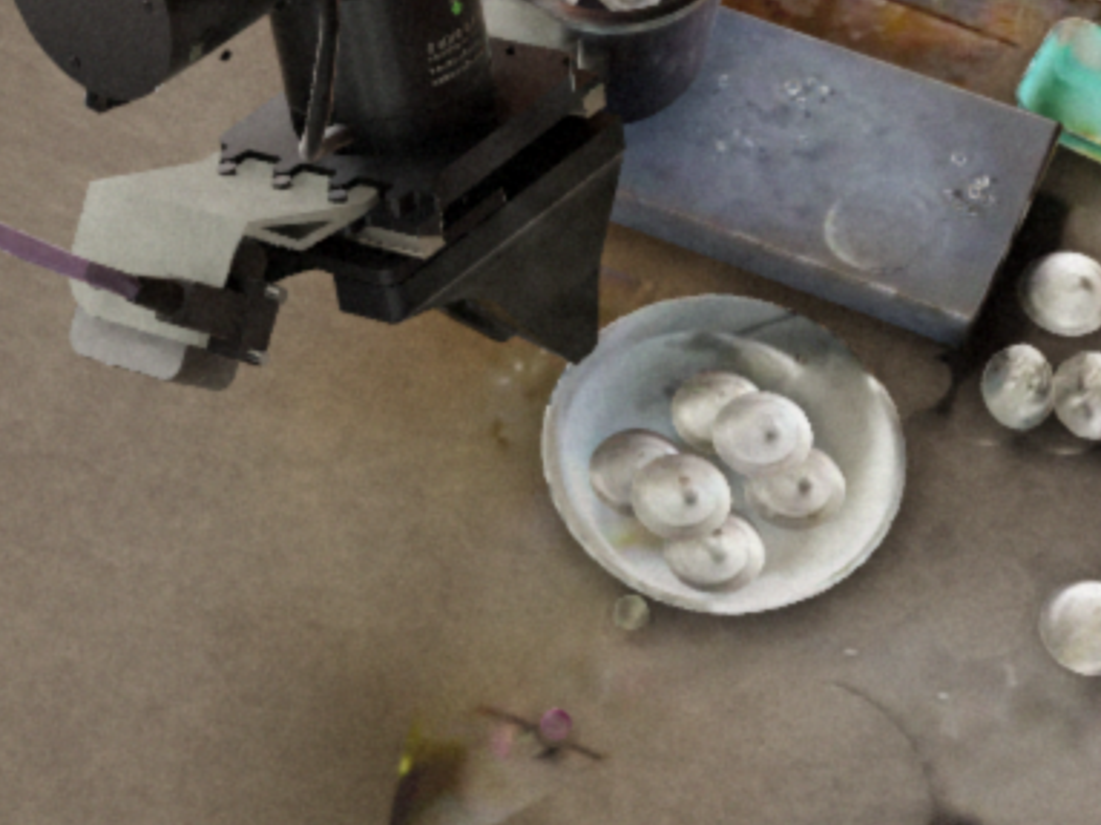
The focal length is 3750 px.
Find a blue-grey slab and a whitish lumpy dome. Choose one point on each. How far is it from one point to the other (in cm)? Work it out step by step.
Blue-grey slab: pixel (872, 165), depth: about 114.6 cm
Whitish lumpy dome: pixel (1013, 369), depth: about 111.6 cm
Offset in the image plane: about 7.3 cm
Depth offset = 114.6 - 111.6 = 3.0 cm
Straight-line distance = sqrt(offset in the image plane^2 + depth offset^2) = sqrt(7.3^2 + 3.0^2) = 7.9 cm
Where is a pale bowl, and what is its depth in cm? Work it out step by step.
Pixel: (607, 386)
Opposite edges: (543, 454), (904, 454)
Size in pixels = 904 - 543 = 361 px
True size: about 10.6 cm
Depth = focal length * true size / size in pixels = 3750 * 10.6 / 361 = 110.1 cm
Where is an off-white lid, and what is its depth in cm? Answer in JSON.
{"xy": [699, 403], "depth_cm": 112.0}
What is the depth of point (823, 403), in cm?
112.2
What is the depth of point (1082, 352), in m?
1.125
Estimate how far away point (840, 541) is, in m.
1.100
